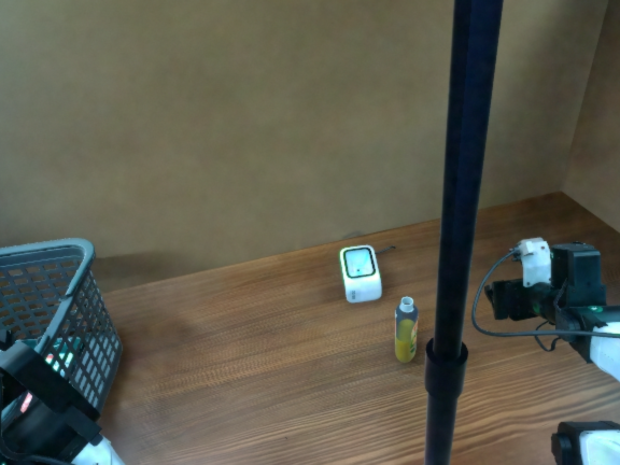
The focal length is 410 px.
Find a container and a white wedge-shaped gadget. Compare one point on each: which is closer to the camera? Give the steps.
Container: pixel (408, 333), depth ≈ 80.5 cm
White wedge-shaped gadget: pixel (358, 284), depth ≈ 98.6 cm
Comparison: 80.5 < 98.6
Answer: container
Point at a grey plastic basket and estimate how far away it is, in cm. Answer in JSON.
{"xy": [87, 381], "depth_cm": 75.1}
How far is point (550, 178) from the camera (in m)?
1.316
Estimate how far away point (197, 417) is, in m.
0.798
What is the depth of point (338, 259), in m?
1.147
